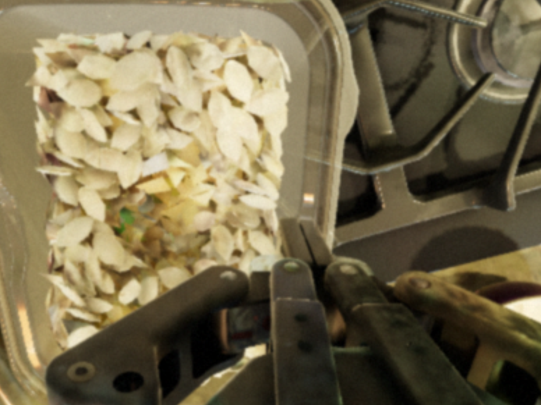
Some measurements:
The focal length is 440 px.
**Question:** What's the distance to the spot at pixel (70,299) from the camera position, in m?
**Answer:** Approximately 0.186 meters

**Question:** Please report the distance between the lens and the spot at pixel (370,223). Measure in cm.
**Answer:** Approximately 35.3 centimeters

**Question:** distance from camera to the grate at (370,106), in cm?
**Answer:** Approximately 32.2 centimeters

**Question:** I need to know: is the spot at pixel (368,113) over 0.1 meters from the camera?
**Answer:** Yes

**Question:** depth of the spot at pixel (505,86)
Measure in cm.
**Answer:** Approximately 34.1 centimeters

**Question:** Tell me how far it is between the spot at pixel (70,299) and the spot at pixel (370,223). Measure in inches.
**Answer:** Approximately 9.3 inches

